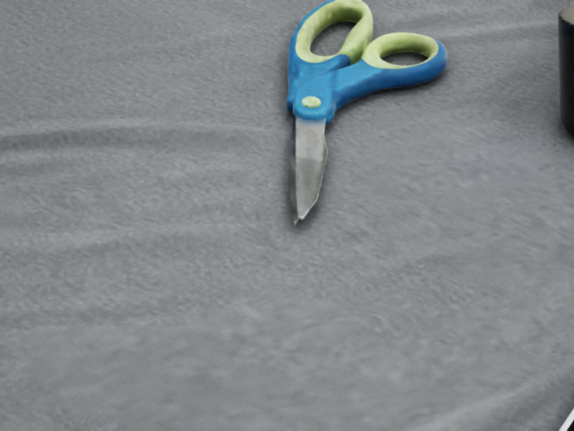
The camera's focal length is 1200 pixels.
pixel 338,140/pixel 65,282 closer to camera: Pixel 65,282
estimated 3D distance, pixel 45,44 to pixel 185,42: 8 centimetres
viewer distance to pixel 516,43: 69 centimetres
